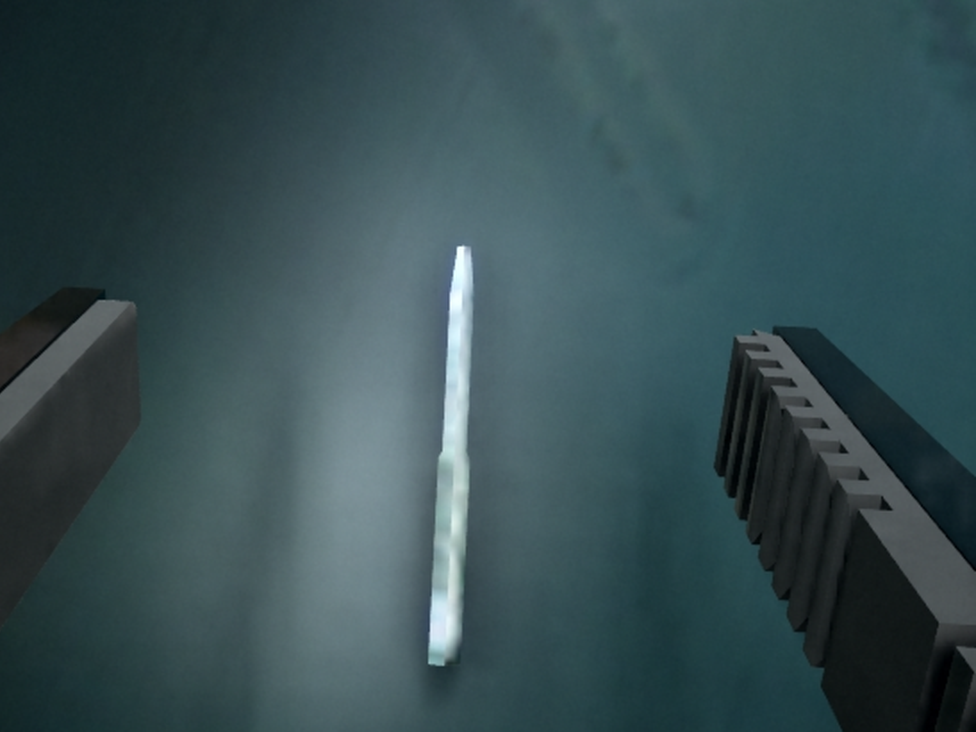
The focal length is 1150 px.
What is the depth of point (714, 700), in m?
0.183
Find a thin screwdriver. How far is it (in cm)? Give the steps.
Pixel: (454, 593)
Edges: (444, 665), (464, 246)
Size in pixels = sqrt((464 - 444)^2 + (665 - 246)^2) = 419 px
Physical size ≈ 6.7 cm
Distance = focal length * physical size / size in pixels = 1150 * 6.7 / 419 = 18.4 cm
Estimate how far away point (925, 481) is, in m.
0.069
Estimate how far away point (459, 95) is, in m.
0.195
